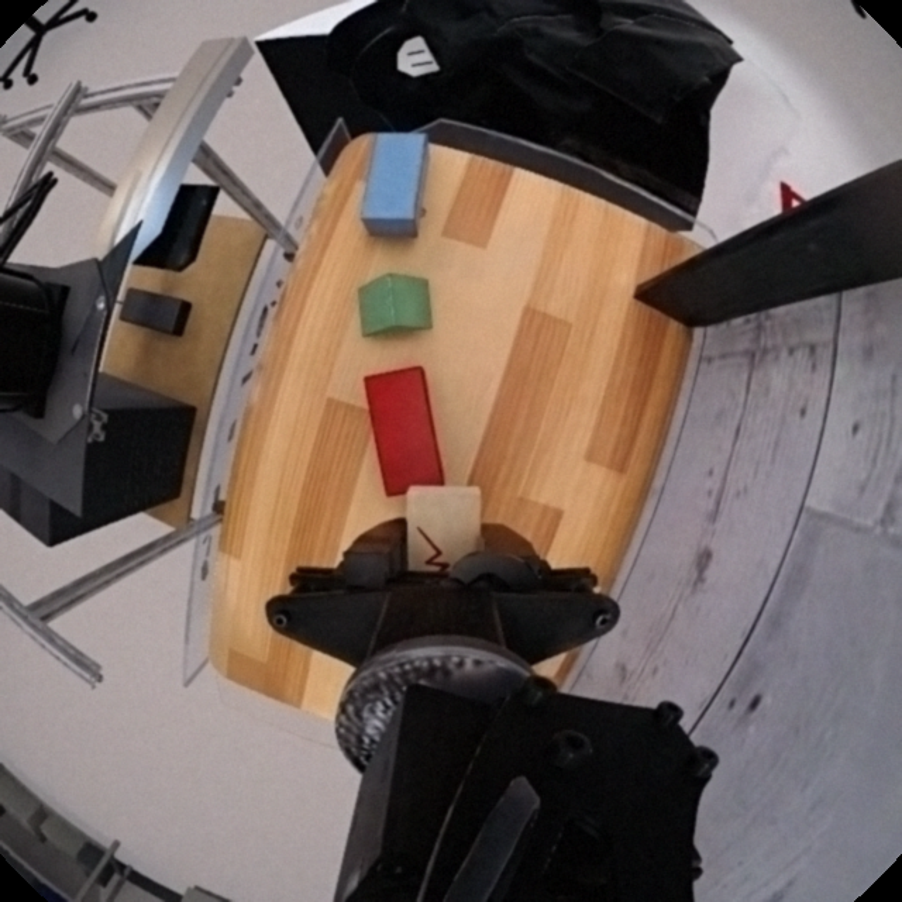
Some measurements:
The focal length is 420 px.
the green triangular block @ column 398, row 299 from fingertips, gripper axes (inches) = 1.0 left / 4.6 up / 1.8 forward
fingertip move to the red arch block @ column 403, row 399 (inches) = 0.8 left / 2.5 up / 1.3 forward
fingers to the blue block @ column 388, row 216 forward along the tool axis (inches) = 1.3
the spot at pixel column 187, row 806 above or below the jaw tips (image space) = below
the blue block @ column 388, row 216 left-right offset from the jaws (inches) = 1.2 left
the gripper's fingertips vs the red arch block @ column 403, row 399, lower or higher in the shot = lower
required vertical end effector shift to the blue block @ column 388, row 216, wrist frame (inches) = 6.3 up
